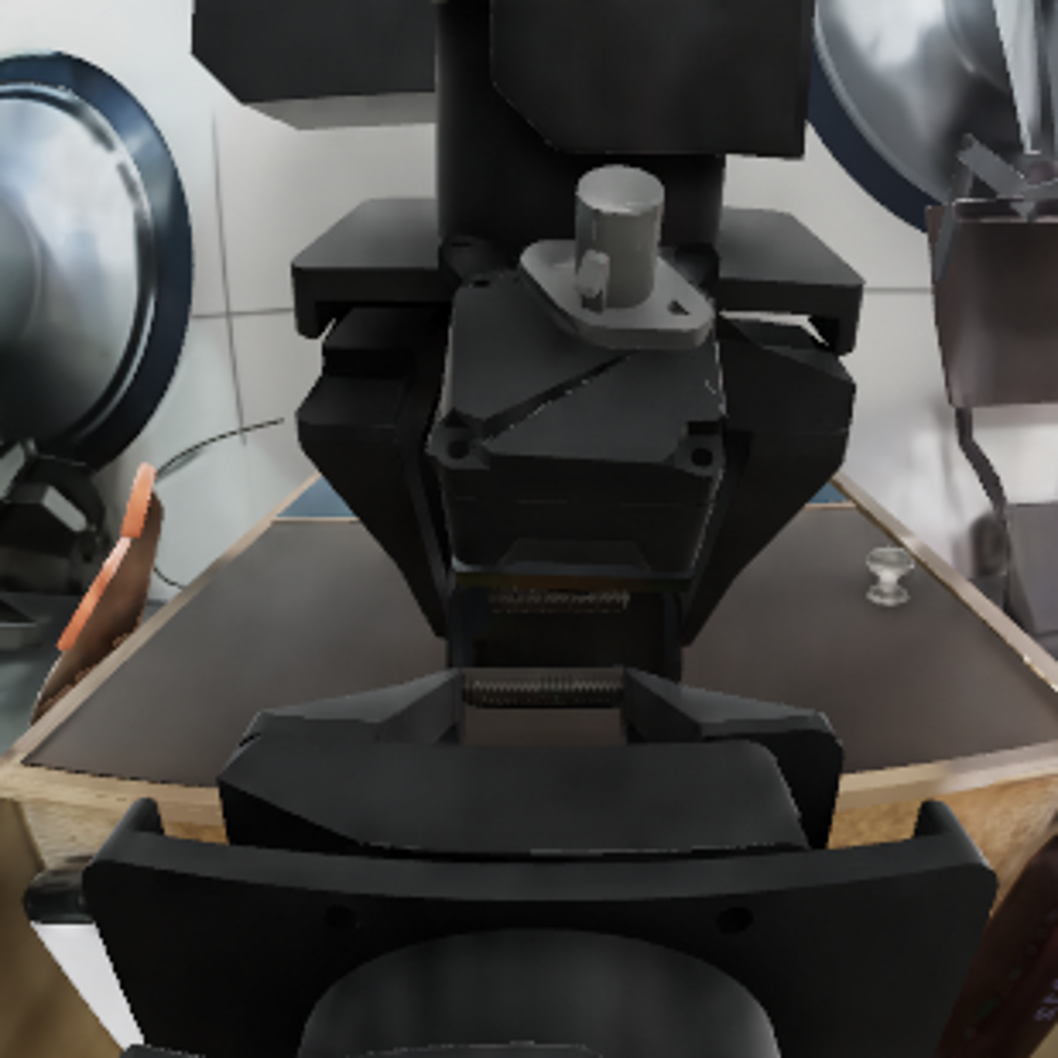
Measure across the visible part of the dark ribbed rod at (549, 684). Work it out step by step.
True size ≈ 3.4 cm
Endpoints: (463, 684), (622, 684)
Size in pixels = 622 − 463 = 159 px
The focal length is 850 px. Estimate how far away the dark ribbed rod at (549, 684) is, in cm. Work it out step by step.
Depth = focal length × true size / size in pixels = 850 × 3.4 / 159 = 18.2 cm
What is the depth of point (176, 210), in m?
1.059
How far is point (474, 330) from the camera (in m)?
0.078
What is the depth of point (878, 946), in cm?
7.6
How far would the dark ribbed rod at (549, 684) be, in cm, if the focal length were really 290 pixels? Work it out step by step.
Depth = focal length × true size / size in pixels = 290 × 3.4 / 159 = 6.2 cm
